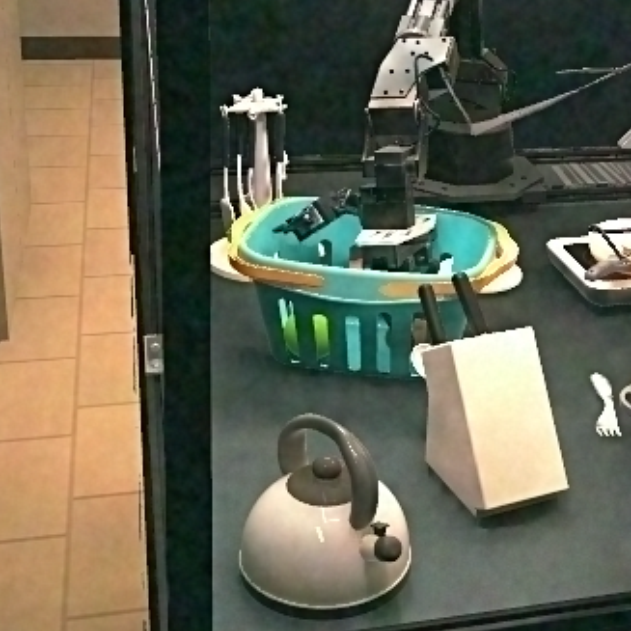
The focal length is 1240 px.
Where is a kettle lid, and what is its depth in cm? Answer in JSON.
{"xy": [329, 481], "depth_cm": 89.2}
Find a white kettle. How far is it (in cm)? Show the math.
Location: (305, 550)
Endpoints: (300, 619), (366, 447)
Size in pixels = sqrt((366 - 300)^2 + (619 - 447)^2) = 184 px
True size: about 12.9 cm
Distance = focal length * true size / size in pixels = 1240 * 12.9 / 184 = 86.9 cm
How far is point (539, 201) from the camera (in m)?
1.668
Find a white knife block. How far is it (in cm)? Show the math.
Location: (504, 390)
Endpoints: (466, 339), (505, 511)
Size in pixels = sqrt((505 - 466)^2 + (511 - 339)^2) = 176 px
True size: about 14.1 cm
Distance = focal length * true size / size in pixels = 1240 * 14.1 / 176 = 99.3 cm
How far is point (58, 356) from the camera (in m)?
2.822
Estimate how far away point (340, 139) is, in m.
1.855
